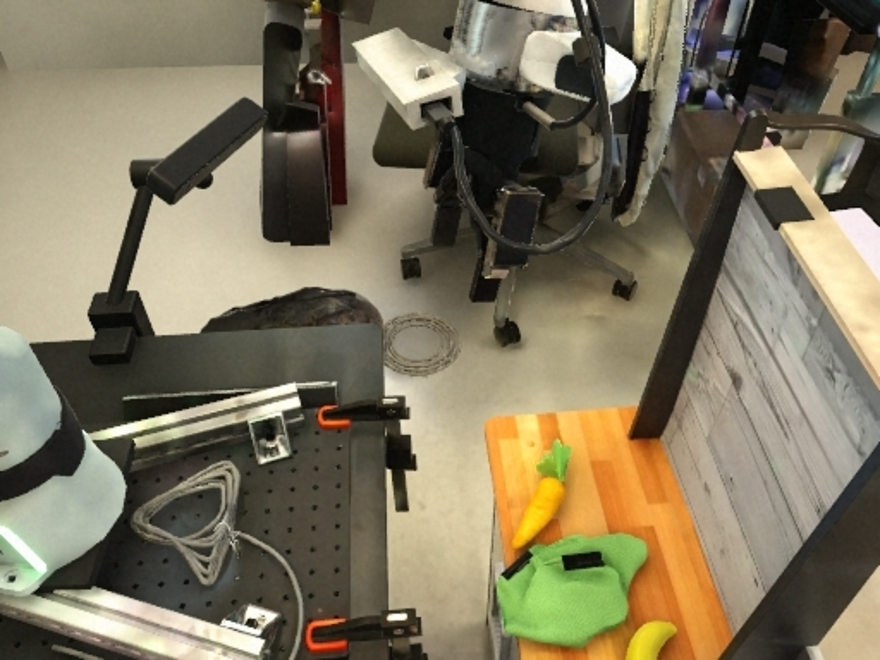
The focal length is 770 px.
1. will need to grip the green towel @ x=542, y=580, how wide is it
6.2 inches.
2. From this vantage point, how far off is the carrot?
38.5 inches.
